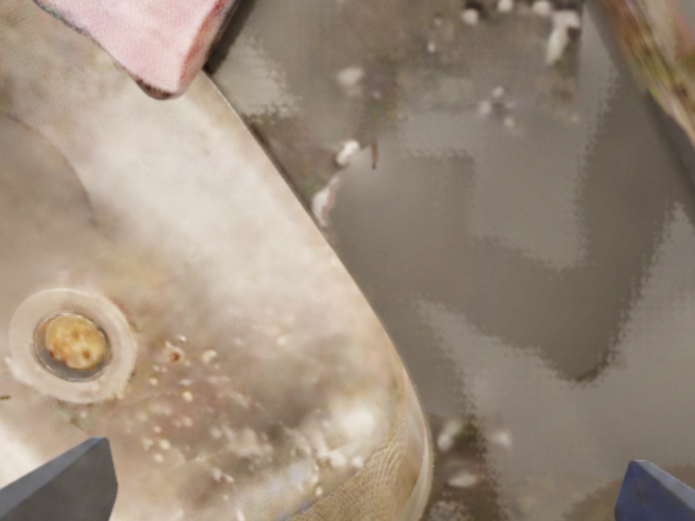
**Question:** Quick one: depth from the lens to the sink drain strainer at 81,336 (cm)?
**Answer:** around 37.4 centimetres

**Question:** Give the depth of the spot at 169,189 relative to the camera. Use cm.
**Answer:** around 33.1 centimetres

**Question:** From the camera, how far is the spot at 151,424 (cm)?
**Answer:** around 38.2 centimetres

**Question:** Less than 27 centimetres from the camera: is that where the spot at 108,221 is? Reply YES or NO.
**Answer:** NO

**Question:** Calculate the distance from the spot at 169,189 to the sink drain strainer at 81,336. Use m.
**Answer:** around 0.125 metres

